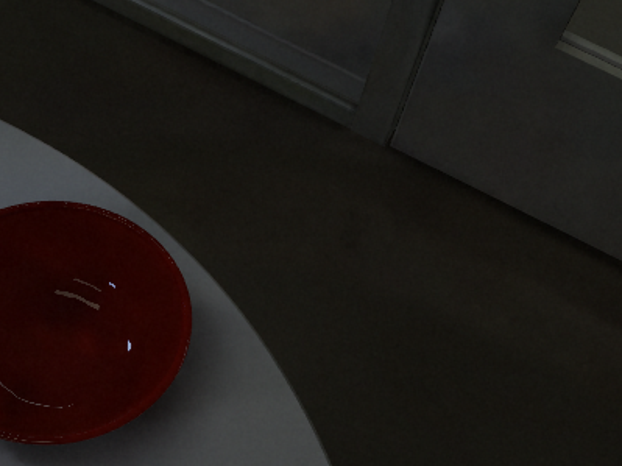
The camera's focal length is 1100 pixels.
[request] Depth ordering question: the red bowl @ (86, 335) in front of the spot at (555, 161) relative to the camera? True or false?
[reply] True
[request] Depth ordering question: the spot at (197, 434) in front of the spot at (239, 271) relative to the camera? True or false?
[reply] True
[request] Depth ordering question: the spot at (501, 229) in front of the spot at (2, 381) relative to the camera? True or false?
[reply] False
